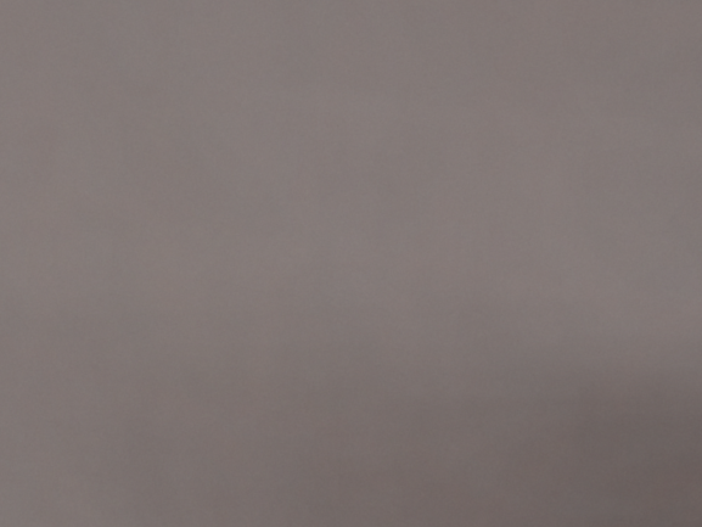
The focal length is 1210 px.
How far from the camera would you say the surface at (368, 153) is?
~14.9 centimetres

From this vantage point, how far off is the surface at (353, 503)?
~17.6 centimetres

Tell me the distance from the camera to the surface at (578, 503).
~15.8 centimetres

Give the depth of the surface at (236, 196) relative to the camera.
~16.1 centimetres

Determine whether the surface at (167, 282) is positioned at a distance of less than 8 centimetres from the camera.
no

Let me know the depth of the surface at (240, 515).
~18.7 centimetres

